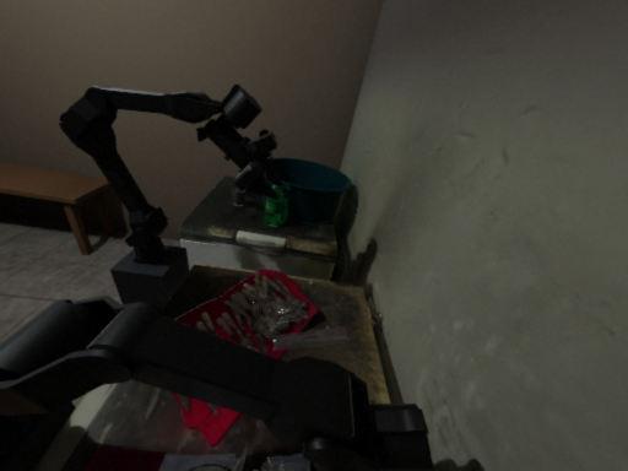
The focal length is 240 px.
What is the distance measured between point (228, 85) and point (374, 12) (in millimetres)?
890

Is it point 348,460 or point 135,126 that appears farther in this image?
point 135,126

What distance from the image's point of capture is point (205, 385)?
18.5 cm

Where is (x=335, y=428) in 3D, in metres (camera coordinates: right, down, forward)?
(0.018, 0.161, 0.197)

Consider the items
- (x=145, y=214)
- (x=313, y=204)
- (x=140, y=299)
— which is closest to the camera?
(x=145, y=214)

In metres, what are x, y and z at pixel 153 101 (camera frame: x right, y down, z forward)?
(-0.326, -0.274, 0.481)

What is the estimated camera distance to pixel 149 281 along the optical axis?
0.671 meters

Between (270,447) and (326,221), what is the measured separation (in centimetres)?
85.1

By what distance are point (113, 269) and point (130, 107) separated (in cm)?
43.3

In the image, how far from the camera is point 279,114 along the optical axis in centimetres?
149.3

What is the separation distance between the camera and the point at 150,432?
380 mm

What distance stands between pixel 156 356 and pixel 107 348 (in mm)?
31

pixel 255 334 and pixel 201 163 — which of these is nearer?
pixel 255 334

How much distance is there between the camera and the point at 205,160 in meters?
1.628

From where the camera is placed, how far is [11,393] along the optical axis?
0.159 m

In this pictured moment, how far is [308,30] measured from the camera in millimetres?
1280

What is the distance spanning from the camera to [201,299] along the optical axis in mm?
613

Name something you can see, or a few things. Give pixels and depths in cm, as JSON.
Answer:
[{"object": "red napkin", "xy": [209, 308], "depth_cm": 59.2}]
